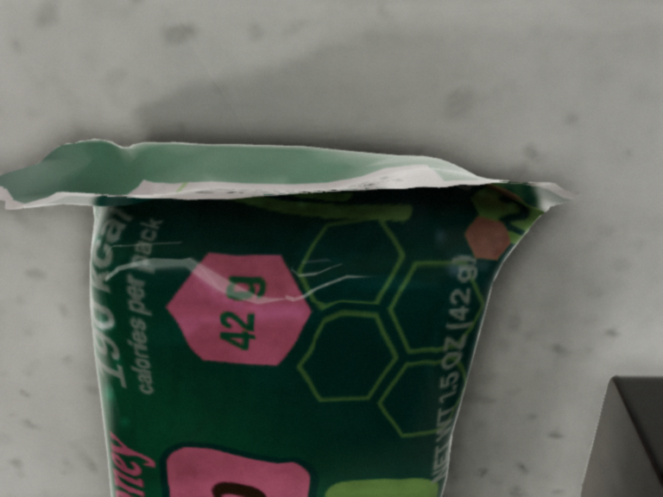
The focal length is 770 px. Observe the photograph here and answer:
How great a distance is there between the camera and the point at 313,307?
0.075 m

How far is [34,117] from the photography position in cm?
8.8

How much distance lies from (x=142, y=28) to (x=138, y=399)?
0.130 ft

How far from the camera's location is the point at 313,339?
76 millimetres

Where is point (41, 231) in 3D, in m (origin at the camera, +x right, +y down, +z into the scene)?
(-0.036, -0.002, 0.096)

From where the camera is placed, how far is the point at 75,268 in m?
0.098

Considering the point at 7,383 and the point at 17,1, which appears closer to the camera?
the point at 17,1

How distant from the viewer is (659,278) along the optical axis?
3.83 inches

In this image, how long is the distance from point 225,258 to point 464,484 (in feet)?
0.210

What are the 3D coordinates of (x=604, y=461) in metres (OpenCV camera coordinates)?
(0.030, 0.023, 0.084)

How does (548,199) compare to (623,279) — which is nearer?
(548,199)

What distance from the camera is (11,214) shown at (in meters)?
0.094

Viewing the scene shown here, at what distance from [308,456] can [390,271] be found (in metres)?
0.025

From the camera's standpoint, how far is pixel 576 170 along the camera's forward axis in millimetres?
90

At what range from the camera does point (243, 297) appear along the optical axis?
2.92 inches

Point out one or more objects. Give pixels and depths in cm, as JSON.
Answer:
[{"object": "green snack pack", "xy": [209, 317], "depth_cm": 7.5}]

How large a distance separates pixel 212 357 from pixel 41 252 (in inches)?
1.31
